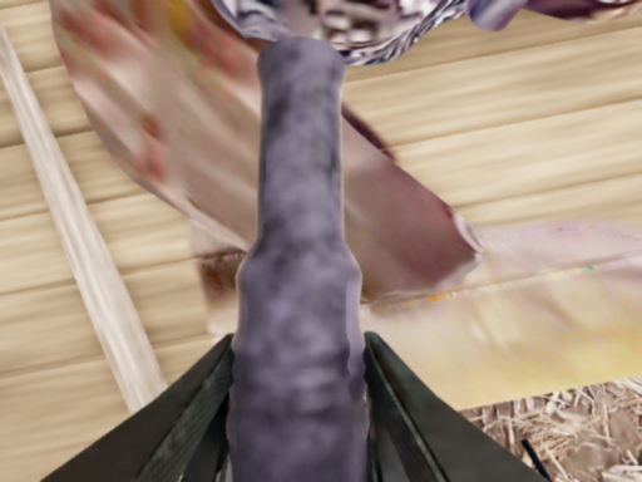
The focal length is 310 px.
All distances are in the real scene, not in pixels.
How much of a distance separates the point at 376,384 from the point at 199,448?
0.047 m

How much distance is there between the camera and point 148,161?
0.165 meters

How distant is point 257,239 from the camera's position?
0.088 m

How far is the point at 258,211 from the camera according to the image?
8.9cm

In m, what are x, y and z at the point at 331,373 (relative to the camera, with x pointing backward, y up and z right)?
(-0.074, -0.031, 0.003)

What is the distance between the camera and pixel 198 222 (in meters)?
0.165

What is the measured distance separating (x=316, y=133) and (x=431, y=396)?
70 millimetres

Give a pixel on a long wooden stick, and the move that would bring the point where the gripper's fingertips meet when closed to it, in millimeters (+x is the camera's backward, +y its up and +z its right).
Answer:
(127,370), offset (-60, -31, -91)

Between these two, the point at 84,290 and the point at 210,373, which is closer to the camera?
the point at 210,373

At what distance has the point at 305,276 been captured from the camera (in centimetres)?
7.5

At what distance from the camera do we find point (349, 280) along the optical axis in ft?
0.264

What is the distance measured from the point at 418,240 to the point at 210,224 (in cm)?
10.9

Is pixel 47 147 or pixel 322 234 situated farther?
pixel 47 147

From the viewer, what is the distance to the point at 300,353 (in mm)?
72

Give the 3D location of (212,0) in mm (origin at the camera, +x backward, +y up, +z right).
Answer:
(-159, 124, -56)

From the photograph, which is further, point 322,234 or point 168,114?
point 168,114

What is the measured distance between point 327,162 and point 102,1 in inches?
6.90

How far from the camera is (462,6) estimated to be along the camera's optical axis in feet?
0.557
